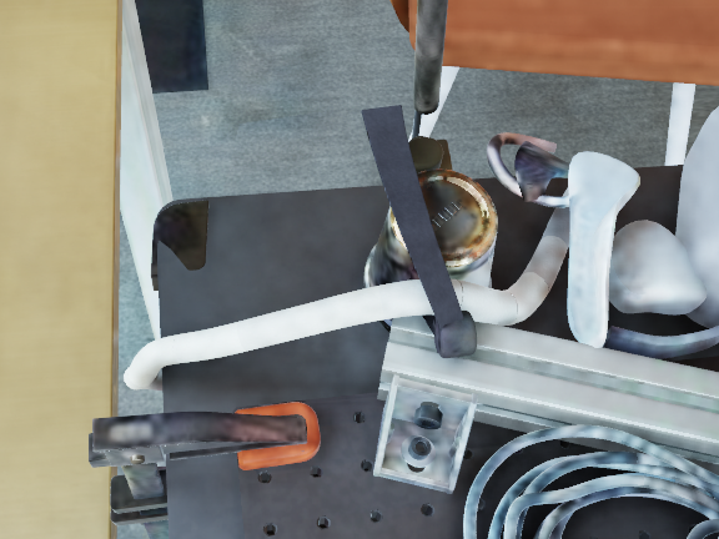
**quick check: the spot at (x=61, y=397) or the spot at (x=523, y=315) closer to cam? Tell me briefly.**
Should be the spot at (x=523, y=315).

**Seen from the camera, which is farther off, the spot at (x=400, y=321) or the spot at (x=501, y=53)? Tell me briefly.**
The spot at (x=501, y=53) is further.

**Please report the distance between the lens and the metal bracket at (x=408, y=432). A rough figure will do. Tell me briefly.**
45 cm, roughly.

